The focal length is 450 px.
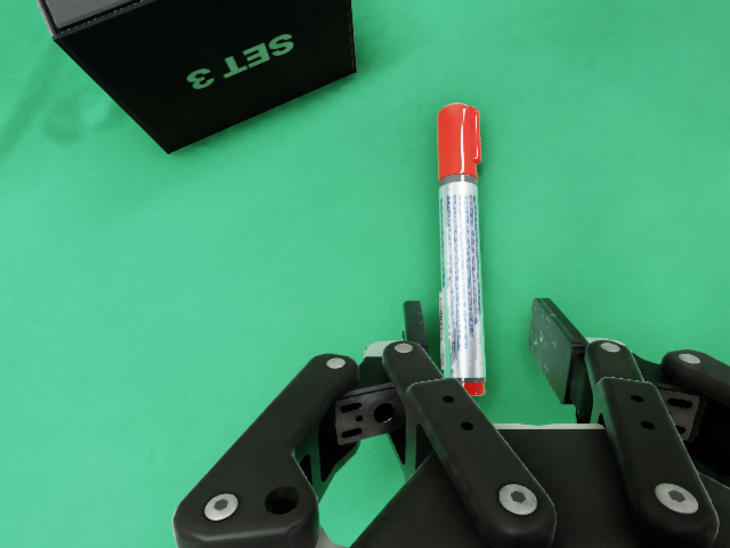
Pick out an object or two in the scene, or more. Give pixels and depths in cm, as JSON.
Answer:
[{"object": "marker", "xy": [467, 317], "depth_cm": 17.8}]

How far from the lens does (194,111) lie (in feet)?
0.644

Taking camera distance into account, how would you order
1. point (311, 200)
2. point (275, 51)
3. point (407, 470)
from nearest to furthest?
point (407, 470)
point (275, 51)
point (311, 200)

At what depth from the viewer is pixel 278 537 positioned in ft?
0.237

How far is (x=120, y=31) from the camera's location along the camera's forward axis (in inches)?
5.83

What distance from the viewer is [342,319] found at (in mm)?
197

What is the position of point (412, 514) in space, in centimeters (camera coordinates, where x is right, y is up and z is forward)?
(0.8, -4.1, 7.5)

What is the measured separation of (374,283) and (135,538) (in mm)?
140

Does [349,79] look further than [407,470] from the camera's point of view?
Yes

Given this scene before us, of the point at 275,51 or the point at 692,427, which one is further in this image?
the point at 275,51

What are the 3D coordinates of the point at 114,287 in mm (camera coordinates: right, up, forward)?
(-110, -6, 204)

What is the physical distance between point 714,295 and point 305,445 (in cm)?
19.8

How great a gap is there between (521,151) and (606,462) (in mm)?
161

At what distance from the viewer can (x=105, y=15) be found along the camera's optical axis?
0.469 feet

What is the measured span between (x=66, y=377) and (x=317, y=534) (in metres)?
0.167

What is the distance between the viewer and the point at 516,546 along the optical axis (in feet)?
0.212

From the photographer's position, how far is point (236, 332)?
19.8 centimetres

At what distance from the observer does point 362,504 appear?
7.17 inches
